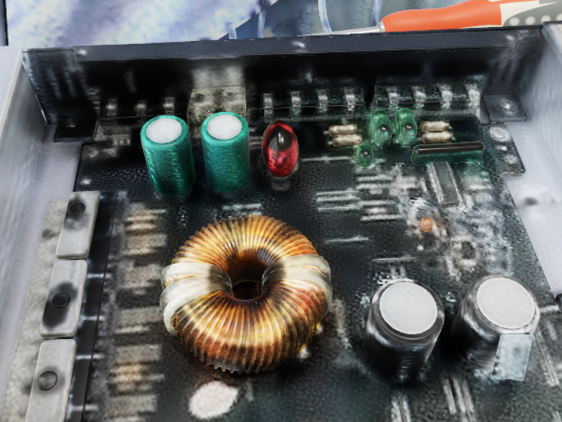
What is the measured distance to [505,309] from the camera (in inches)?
6.91

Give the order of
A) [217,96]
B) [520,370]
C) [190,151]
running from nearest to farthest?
[520,370]
[190,151]
[217,96]

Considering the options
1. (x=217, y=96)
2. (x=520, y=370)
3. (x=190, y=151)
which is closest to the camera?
(x=520, y=370)

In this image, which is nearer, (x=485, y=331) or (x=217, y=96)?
(x=485, y=331)

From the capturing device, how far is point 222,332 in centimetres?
17.2

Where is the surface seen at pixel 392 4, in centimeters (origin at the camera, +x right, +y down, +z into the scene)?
(7.7, -14.4, 41.7)

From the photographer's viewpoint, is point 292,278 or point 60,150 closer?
point 292,278

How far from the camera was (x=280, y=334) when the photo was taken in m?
0.172

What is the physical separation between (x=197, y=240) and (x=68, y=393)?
56 millimetres

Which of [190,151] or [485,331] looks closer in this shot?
[485,331]

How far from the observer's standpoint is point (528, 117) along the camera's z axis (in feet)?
0.854

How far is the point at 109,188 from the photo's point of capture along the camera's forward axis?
0.231 m

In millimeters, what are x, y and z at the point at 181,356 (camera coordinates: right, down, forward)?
(-30, 44, 191)

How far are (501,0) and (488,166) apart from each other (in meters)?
0.102

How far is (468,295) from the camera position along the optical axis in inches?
7.05

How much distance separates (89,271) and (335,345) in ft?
0.277

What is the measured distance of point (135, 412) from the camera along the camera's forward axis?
18.1 cm

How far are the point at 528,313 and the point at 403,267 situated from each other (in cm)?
4.7

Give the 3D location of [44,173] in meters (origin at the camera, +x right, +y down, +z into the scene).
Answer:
(-0.092, -0.015, 0.239)

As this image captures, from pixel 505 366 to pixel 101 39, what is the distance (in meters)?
0.294

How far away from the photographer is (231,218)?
0.640 ft

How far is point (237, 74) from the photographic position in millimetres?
243

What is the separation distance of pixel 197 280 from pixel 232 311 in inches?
0.54
